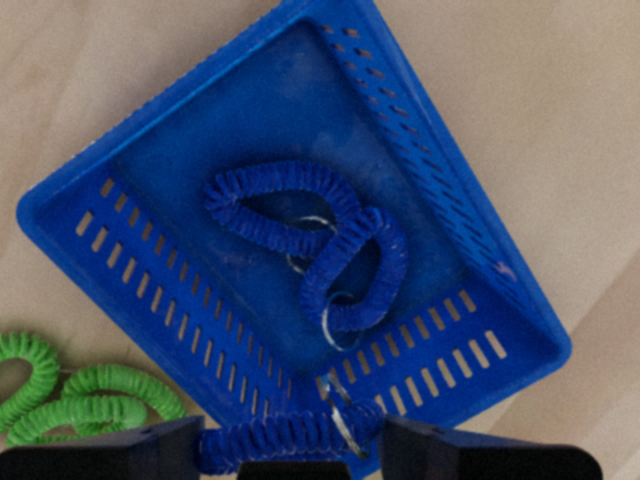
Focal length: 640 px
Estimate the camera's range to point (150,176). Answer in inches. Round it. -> Approximately 9 in.
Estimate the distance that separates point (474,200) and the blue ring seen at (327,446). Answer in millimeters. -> Approximately 83 mm.
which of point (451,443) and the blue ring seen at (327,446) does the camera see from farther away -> The blue ring seen at (327,446).
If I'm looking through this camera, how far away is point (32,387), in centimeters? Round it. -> Approximately 26 cm.
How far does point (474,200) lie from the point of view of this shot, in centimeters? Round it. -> Approximately 19 cm.
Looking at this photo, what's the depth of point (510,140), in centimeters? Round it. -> Approximately 25 cm.
